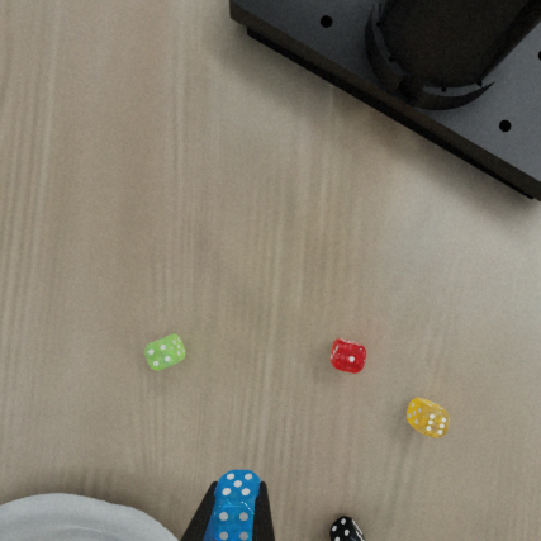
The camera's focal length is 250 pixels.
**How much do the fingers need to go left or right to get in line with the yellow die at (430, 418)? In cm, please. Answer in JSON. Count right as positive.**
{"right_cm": 8.6}

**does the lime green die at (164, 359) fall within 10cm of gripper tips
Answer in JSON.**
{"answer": true}

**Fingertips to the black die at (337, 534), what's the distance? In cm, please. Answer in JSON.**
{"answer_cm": 8.2}

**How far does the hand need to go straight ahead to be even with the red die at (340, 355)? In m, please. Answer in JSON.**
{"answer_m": 0.039}

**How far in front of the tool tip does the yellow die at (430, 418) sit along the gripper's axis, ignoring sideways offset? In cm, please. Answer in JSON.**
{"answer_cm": 3.9}

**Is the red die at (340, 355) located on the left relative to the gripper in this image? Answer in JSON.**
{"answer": false}

